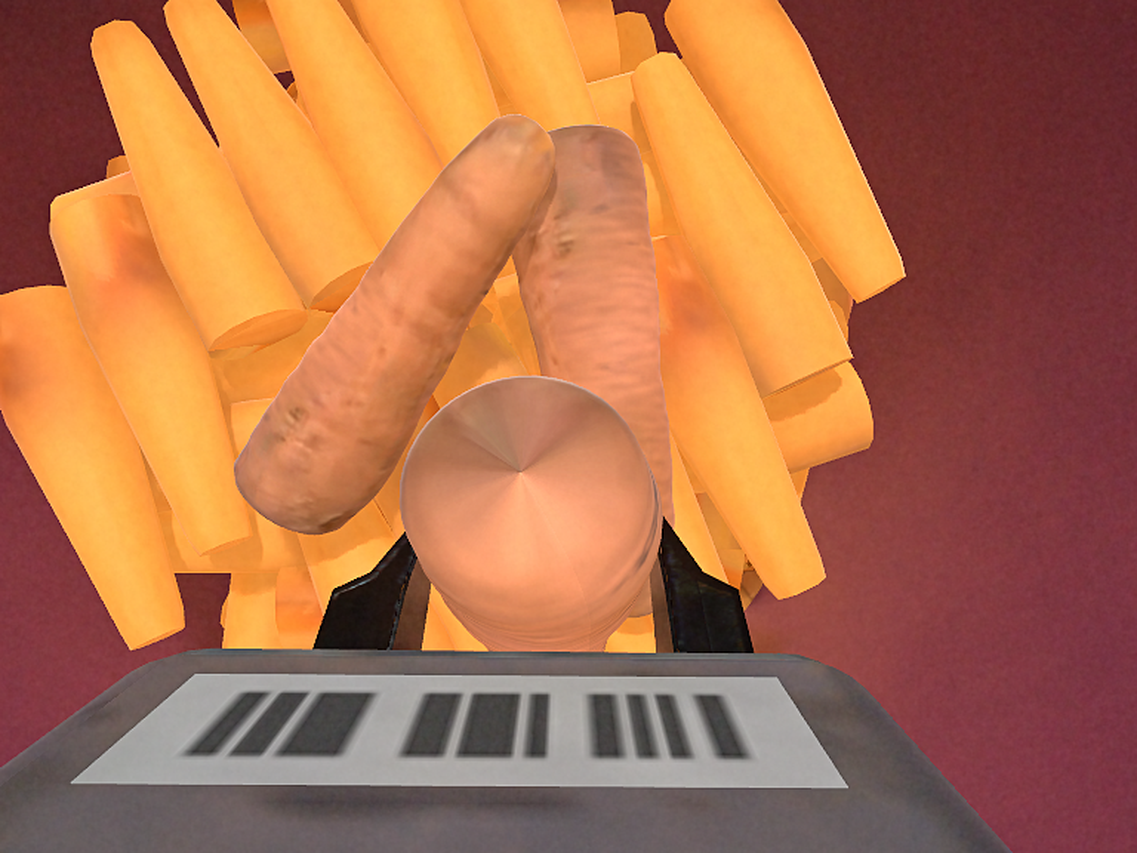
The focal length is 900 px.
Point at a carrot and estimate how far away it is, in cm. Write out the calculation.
Location: (502, 541)
Opposite edges: (401, 513), (662, 513)
Size in pixels = 662 - 401 = 261 px
True size: about 4.2 cm
Distance from the camera = focal length * true size / size in pixels = 900 * 4.2 / 261 = 14.5 cm
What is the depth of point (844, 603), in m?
0.375
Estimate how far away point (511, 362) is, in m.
0.329
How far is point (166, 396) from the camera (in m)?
0.325
